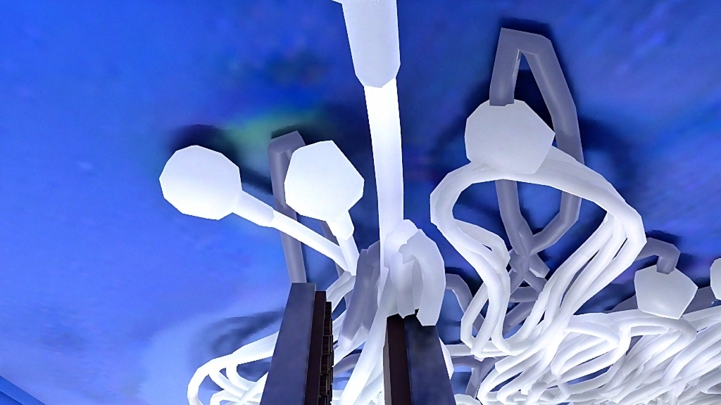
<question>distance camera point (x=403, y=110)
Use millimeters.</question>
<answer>about 99 mm</answer>
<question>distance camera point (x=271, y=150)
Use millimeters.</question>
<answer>about 101 mm</answer>
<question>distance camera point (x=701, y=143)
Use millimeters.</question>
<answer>about 107 mm</answer>
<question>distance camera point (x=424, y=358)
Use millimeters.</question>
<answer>about 81 mm</answer>
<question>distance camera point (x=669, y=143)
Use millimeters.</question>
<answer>about 106 mm</answer>
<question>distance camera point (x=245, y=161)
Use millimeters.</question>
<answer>about 109 mm</answer>
